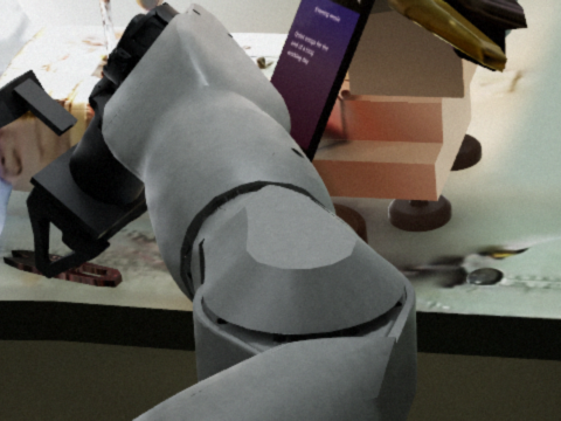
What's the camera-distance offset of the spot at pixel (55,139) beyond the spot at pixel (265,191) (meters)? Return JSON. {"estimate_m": 0.54}
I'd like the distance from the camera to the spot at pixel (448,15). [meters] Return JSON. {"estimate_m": 1.69}
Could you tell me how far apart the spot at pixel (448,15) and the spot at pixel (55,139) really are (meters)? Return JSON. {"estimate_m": 0.35}
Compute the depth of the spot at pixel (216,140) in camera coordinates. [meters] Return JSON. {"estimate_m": 1.40}
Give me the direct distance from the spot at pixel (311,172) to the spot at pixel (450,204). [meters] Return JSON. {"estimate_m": 0.45}
